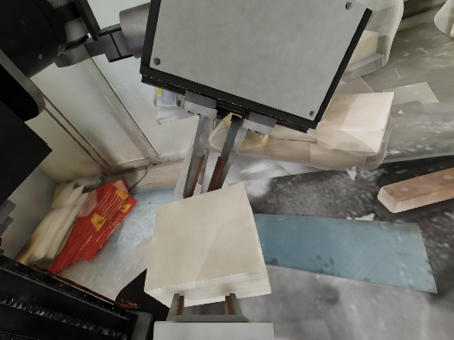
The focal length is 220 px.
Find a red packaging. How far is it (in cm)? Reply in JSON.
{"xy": [103, 218], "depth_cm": 180.4}
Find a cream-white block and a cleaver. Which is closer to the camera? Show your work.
Cream-white block: at (372, 129), depth ≈ 26.6 cm
Cleaver: at (418, 188), depth ≈ 23.0 cm
Compare the depths: 23.0 < 26.6
Closer to the camera: cleaver
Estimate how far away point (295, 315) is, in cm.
22.2
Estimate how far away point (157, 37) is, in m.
0.138
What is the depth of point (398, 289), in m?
0.205
